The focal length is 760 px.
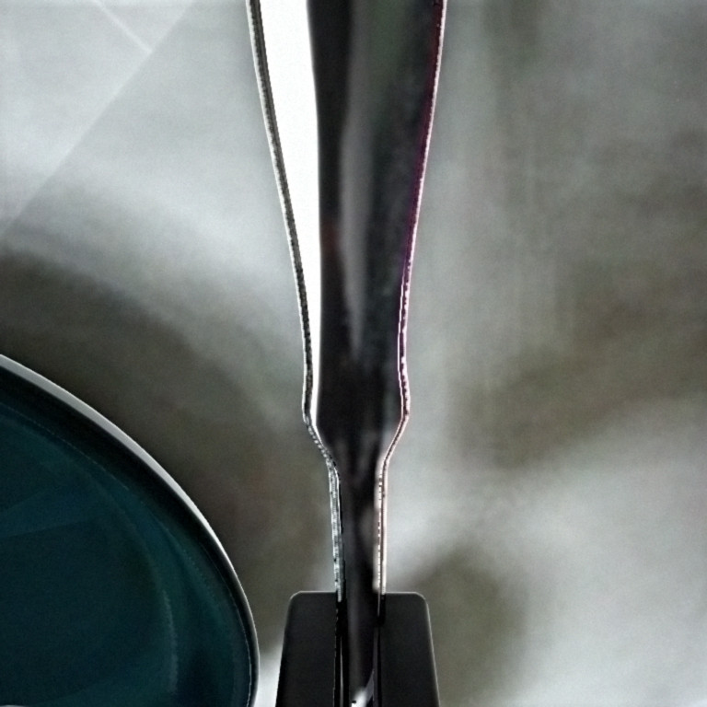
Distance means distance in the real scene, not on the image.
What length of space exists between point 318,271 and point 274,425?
6.0cm

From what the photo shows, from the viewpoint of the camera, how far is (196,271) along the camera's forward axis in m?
0.115

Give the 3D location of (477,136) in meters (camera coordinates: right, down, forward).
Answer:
(0.017, -0.029, 0.103)

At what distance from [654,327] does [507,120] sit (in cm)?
4.1

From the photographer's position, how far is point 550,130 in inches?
4.01

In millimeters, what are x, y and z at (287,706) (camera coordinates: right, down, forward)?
(-7, 38, 81)

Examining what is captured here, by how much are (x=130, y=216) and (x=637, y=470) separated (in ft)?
0.311

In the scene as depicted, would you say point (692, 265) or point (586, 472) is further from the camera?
point (586, 472)

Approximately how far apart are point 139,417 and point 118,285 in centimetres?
2.5

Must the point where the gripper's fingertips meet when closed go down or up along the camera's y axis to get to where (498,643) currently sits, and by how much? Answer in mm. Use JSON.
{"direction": "down", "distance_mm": 21}

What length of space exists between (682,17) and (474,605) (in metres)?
0.111

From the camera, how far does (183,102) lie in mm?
101

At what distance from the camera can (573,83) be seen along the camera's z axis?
0.098 meters

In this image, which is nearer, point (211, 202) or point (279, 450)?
point (211, 202)

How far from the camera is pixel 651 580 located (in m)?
0.148

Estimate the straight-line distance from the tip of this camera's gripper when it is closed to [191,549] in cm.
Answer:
2.7

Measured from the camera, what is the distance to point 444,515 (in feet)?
0.460

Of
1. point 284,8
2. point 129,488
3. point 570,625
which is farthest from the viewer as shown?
point 570,625

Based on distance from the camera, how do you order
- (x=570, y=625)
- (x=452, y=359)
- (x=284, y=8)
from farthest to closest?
(x=570, y=625) > (x=452, y=359) > (x=284, y=8)

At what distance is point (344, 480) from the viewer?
0.083 m

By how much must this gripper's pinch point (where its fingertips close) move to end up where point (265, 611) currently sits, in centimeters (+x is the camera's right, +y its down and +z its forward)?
(-1.9, 1.3, 5.2)

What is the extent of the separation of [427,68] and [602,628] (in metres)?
0.128

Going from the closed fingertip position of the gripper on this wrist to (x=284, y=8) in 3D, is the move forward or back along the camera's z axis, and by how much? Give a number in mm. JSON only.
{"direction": "back", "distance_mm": 39}

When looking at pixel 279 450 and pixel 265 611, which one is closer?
pixel 279 450

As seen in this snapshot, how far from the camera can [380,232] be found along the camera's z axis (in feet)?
0.244

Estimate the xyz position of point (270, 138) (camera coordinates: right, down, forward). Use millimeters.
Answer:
(-8, -20, 70)

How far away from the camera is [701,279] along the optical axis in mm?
113
